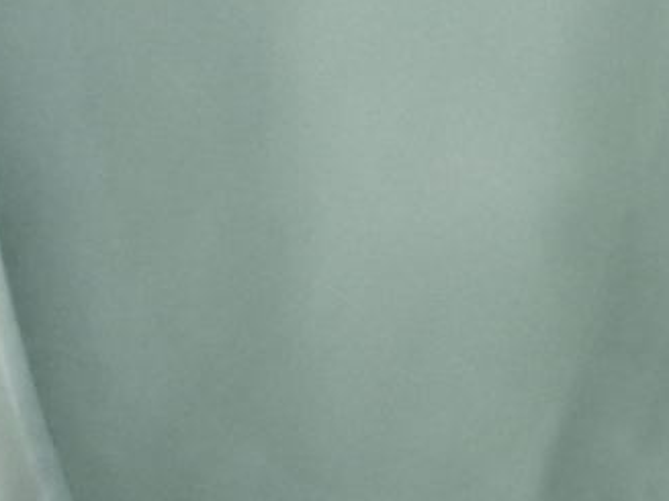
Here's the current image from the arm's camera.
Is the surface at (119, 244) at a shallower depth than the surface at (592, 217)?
Yes
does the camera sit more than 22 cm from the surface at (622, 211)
Yes
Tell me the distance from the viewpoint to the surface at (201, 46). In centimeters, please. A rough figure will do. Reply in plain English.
Estimated at 24 cm.
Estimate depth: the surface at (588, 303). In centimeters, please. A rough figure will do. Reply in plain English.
Around 30 cm.
